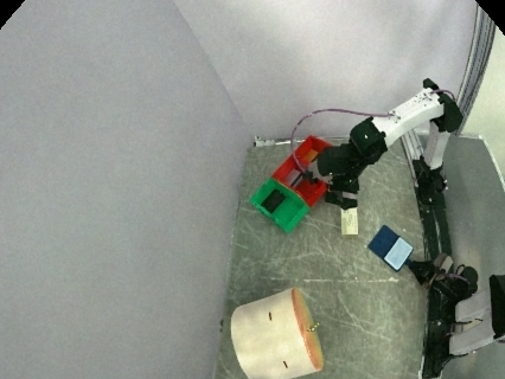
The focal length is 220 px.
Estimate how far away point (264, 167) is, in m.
0.93
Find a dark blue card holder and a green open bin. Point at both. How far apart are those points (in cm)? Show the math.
Dark blue card holder: pixel (388, 248), depth ≈ 61.8 cm
Green open bin: pixel (293, 203), depth ≈ 80.8 cm
Gap across the image ≈ 33.7 cm
Depth gap = 80.8 − 61.8 = 19.0 cm
Distance = √(gap across the image² + depth gap²) = √(33.7² + 19.0²) = 38.7 cm
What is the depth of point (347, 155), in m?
0.44
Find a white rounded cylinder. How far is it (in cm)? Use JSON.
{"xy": [274, 320], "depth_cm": 42.9}
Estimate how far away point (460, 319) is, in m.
0.32
